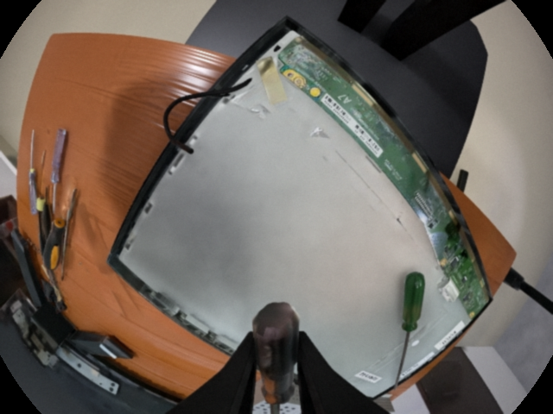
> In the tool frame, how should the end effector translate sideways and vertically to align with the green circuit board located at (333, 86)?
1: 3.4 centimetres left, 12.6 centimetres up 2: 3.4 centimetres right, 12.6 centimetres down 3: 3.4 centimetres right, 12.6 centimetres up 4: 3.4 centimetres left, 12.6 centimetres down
3
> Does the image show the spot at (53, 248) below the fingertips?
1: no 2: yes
1
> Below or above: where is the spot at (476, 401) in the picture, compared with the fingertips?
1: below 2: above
1
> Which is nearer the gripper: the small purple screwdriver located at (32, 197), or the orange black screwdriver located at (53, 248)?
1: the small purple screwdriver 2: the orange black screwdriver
2
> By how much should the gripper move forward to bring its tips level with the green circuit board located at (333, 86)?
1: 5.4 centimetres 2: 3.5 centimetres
1
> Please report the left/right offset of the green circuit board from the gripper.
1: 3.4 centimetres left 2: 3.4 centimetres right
2
